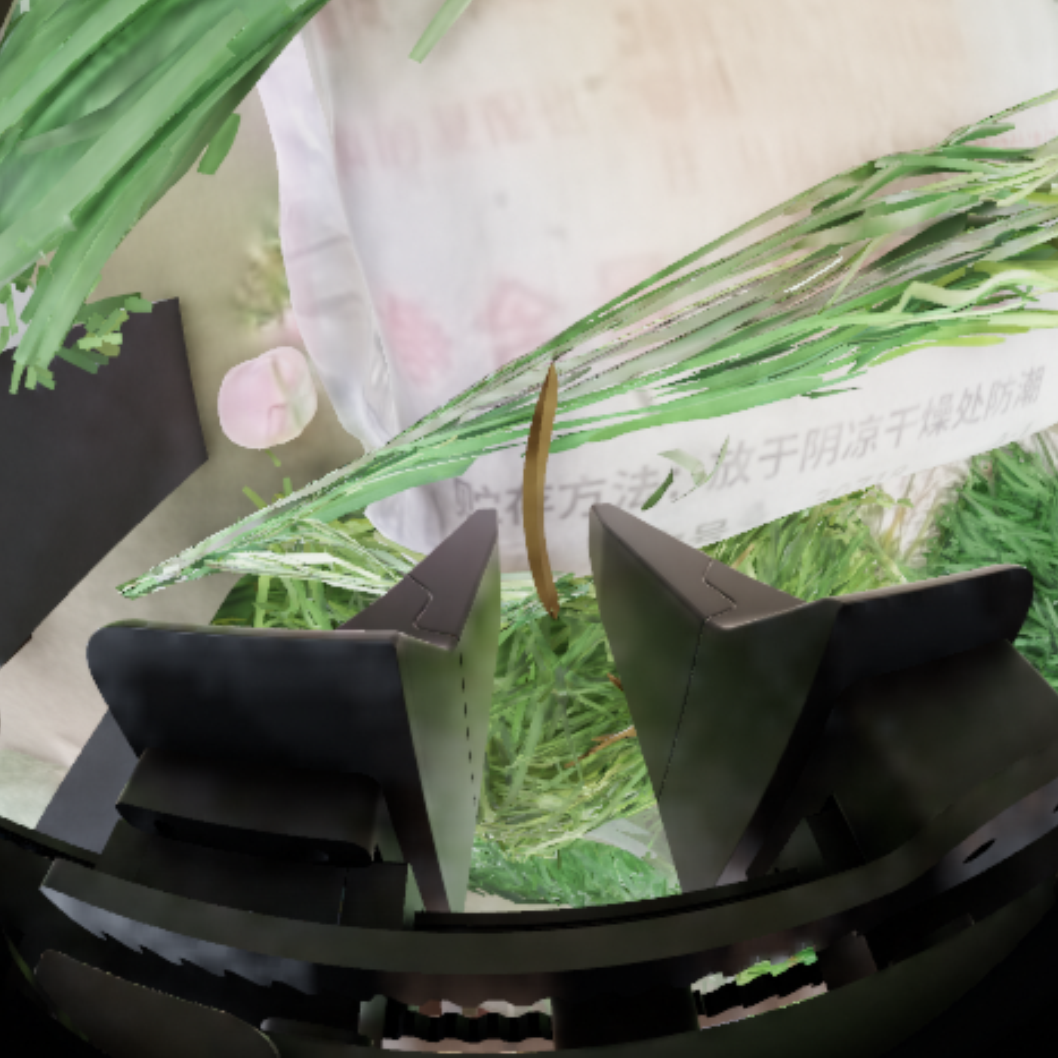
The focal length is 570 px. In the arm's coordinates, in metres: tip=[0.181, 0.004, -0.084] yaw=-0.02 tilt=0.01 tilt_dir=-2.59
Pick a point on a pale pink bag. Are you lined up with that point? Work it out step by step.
Pale pink bag: pixel (263, 406)
Going straight down, the gripper lands at: (538, 502)
Error right in the image ≈ -0.168 m
Error up in the image ≈ -0.045 m (measured in the arm's xy plane; from this camera angle, the point appears above the landing spot)
Image right, in the arm's axes = (cos(yaw), sin(yaw)) = (cos(-0.02), sin(-0.02)) = (1.000, -0.020)
Image up, in the arm's axes = (-sin(yaw), cos(yaw)) = (0.020, 1.000)
Move = error right × image right + error up × image up = -0.168 × (1.000, -0.020) + (-0.045) × (0.020, 1.000) = (-0.169, -0.042) m
Target = tip + move = (0.181, 0.004) + (-0.169, -0.042) = (0.012, -0.038) m
Distance to move = √((-0.169)² + (-0.042)²) = 0.174 m
Lined up (within 0.02 m)? 0.174 ≥ 0.02, so no
